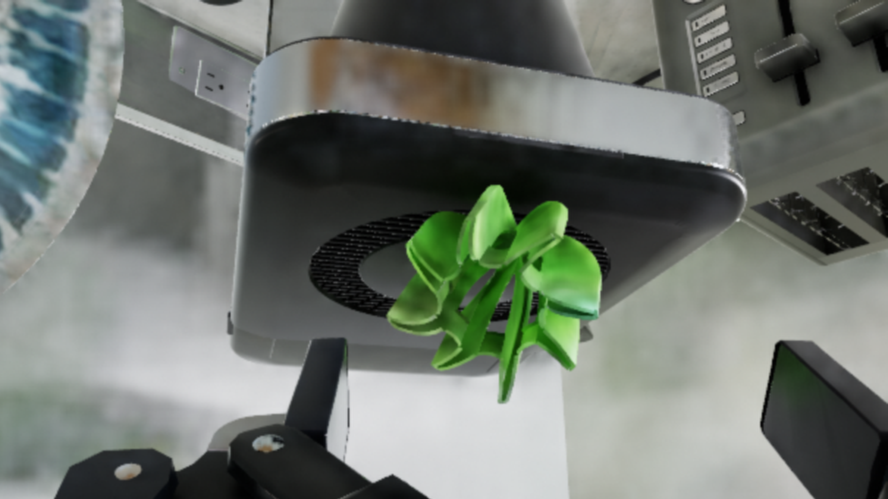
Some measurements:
How far in front of the tool tip does point 887,94 sit along the gripper's axis, ignoring sideways offset?
Options: 0.313 m | 0.673 m
=> 0.313 m
Compute the left/right, up/down and forward/back components of the move to point 736,75, in the hand frame.
Options: 0.194 m left; 0.025 m up; 0.395 m forward | 0.194 m right; 0.025 m down; 0.395 m forward | 0.194 m right; 0.025 m up; 0.395 m forward | 0.194 m left; 0.025 m down; 0.395 m forward
=> 0.194 m right; 0.025 m up; 0.395 m forward
Relative to my fingertips, how far to the side is point 887,94?
Options: 0.252 m right | 0.252 m left
=> 0.252 m right
